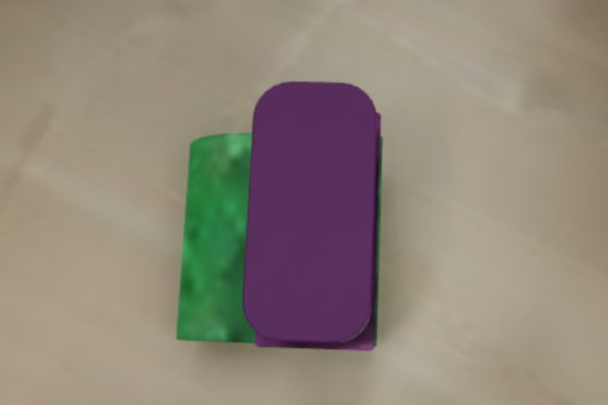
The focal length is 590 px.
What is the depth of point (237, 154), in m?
0.175
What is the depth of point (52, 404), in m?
0.205
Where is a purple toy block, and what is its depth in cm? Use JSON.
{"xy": [337, 195], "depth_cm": 13.1}
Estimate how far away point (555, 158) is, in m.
0.211
